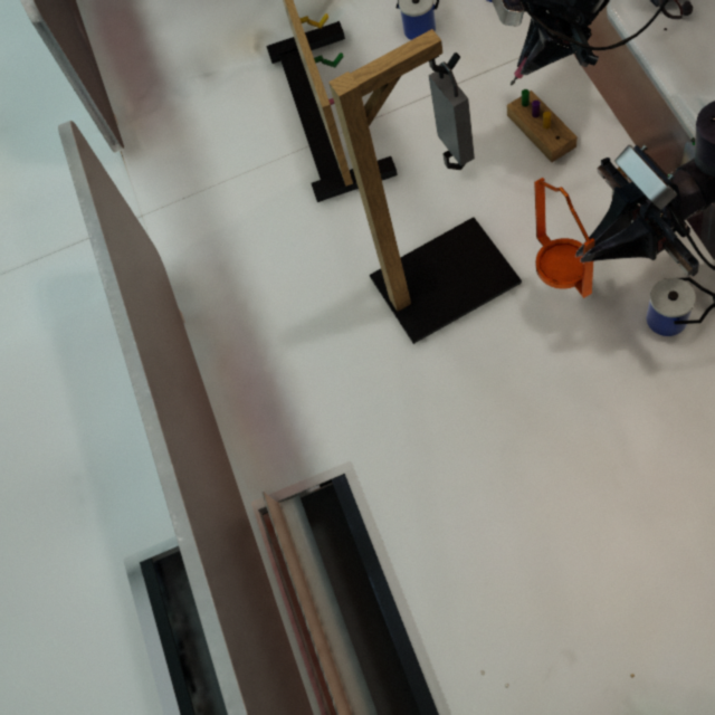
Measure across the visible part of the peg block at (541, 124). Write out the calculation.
Physical size: about 4.9 cm
Edge pixels: (529, 138), (553, 113)
Apparent size = sqrt((553 - 529)^2 + (138 - 113)^2) = 35 px
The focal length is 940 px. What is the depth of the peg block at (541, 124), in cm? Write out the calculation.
Distance = focal length * physical size / apparent size = 940 * 4.9 / 35 = 131.6 cm
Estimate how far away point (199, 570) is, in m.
0.823
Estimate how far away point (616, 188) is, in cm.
104.5
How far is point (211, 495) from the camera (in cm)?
99.8
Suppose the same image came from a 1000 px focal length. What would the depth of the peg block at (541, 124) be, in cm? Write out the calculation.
Distance = focal length * physical size / apparent size = 1000 * 4.9 / 35 = 140.0 cm
